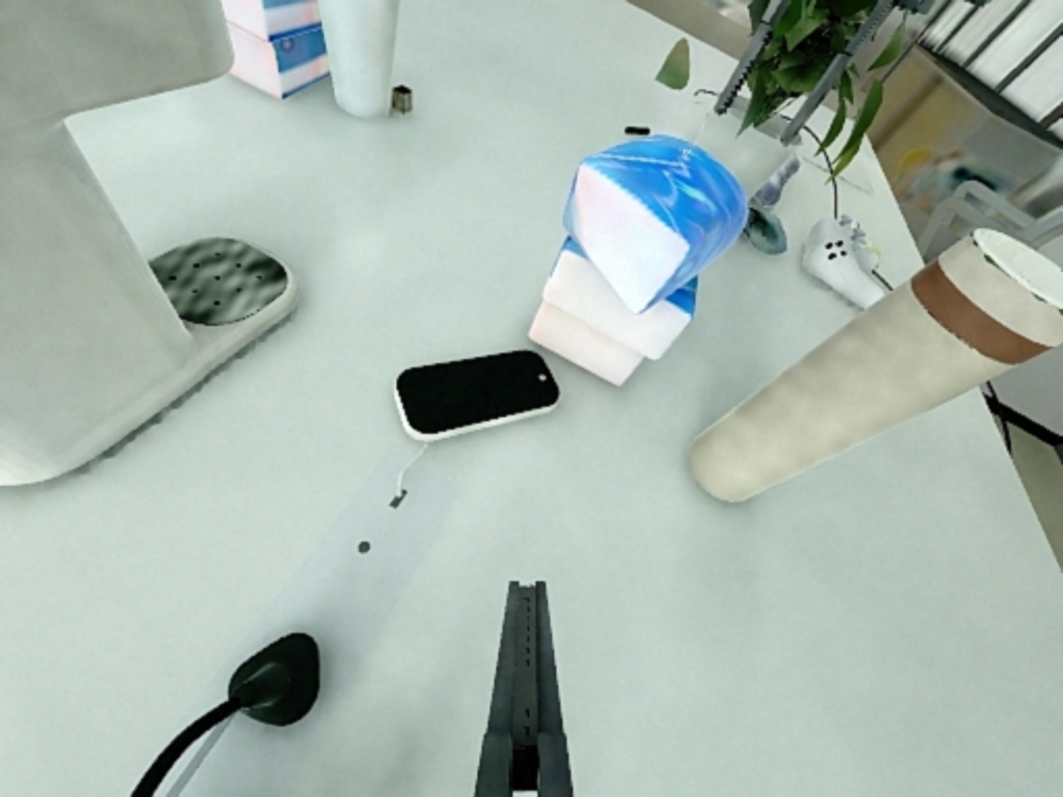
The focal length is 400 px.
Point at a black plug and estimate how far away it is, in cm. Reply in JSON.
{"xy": [264, 681], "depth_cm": 16.4}
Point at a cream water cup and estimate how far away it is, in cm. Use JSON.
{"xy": [889, 353], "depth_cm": 20.7}
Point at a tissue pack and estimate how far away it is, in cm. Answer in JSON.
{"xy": [652, 210], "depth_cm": 23.2}
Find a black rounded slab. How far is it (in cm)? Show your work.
Position in the image: (503, 391)
Endpoints: (398, 410), (549, 372)
Apparent size = √((549 - 398)² + (410 - 372)²) = 156 px
Real size ≈ 12.6 cm
Depth = focal length × real size / apparent size = 400 × 12.6 / 156 = 32.3 cm
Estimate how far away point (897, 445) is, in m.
0.448
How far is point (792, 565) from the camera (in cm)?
32.2
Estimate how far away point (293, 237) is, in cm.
35.9
